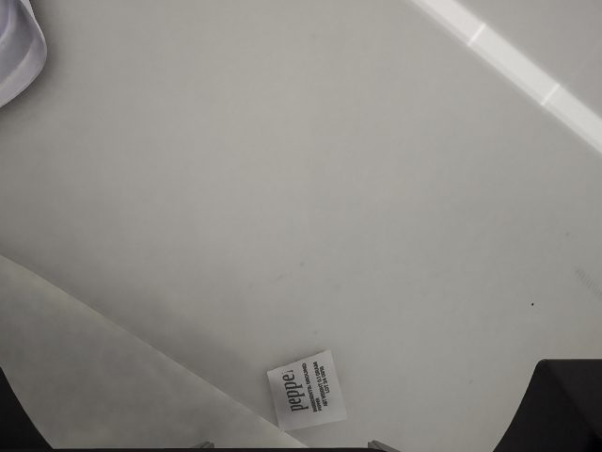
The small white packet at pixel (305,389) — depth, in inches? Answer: 7.5 in
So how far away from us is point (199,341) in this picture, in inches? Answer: 7.5 in
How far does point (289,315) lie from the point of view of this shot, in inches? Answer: 7.5 in
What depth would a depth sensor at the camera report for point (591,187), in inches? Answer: 7.0 in
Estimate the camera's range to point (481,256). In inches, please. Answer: 7.2 in
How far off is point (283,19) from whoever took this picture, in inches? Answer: 6.6 in
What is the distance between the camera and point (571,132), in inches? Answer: 6.9 in
